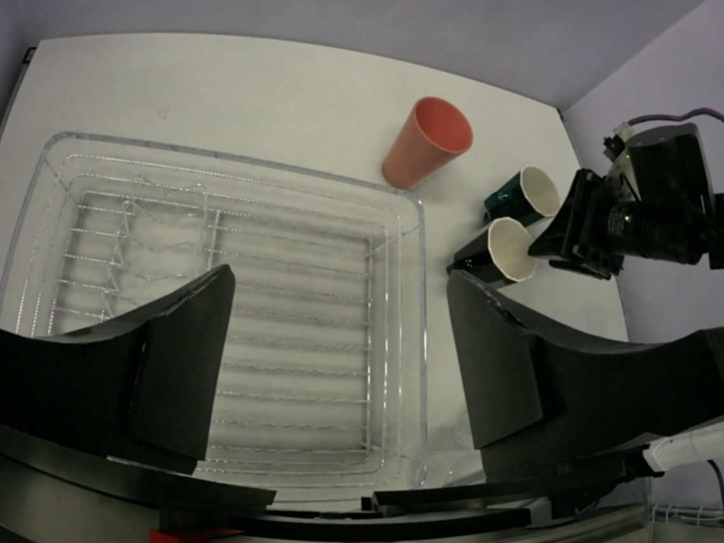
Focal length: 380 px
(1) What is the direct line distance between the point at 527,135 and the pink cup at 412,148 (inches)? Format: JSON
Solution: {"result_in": 16.4}
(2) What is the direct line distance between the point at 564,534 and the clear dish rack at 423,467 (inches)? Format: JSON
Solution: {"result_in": 13.4}
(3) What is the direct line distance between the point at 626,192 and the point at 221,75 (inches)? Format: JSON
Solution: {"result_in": 22.2}
